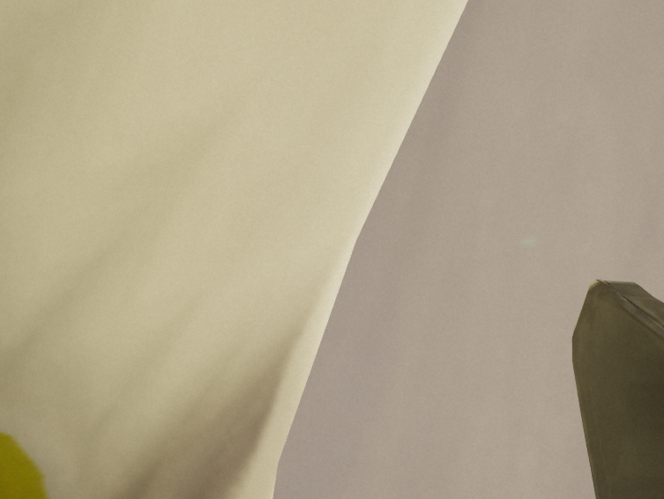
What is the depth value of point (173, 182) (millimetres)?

About 79 mm.

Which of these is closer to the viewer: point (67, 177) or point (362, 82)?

Point (67, 177).

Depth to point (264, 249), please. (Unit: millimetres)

About 111 mm.

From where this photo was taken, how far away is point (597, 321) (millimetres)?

About 141 mm.

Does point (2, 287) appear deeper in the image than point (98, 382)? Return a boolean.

False

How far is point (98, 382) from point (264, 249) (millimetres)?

About 25 mm.

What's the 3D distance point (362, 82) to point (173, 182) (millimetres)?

About 34 mm.

